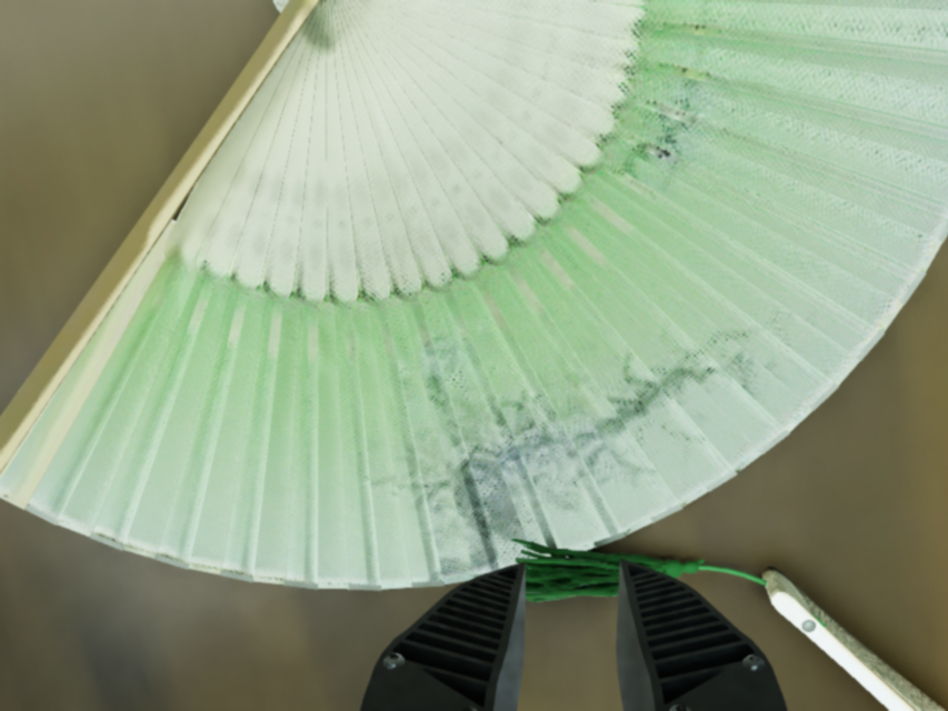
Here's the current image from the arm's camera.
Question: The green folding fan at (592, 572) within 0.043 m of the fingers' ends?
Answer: No.

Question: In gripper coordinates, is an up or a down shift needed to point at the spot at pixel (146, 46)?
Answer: Up.

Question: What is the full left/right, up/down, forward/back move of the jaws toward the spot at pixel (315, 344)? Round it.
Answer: Left 0.08 m, then up 0.05 m, then forward 0.08 m.

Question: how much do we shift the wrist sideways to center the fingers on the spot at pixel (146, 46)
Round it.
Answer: Left 0.13 m.

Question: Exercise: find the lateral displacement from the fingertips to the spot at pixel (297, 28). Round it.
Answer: Left 0.07 m.

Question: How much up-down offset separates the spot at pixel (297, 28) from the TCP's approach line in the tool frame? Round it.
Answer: Up 0.14 m.

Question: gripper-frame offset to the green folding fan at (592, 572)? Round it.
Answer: Right 0.01 m, then down 0.03 m, then forward 0.08 m.

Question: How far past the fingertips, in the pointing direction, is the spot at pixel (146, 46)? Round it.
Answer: Around 0.10 m.

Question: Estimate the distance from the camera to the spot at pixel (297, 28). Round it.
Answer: Around 0.23 m.

